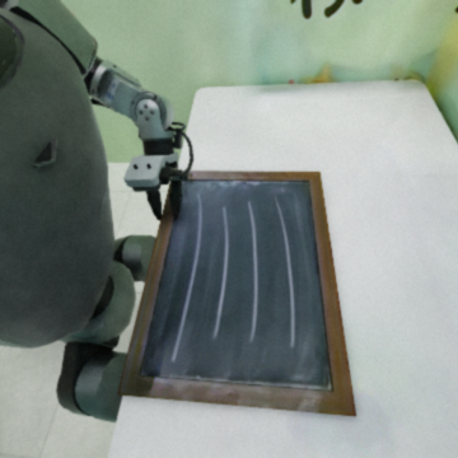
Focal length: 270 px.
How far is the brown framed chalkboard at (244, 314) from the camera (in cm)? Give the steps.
Physical span ≈ 39.1 cm
Edges: (236, 405), (257, 171)
Apparent span = √((257 − 236)² + (405 − 171)²) = 235 px
Distance = focal length × physical span / apparent span = 270 × 39.1 / 235 = 44.9 cm
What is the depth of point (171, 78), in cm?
72.3
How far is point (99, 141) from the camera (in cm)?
24.3
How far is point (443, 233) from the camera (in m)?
0.445
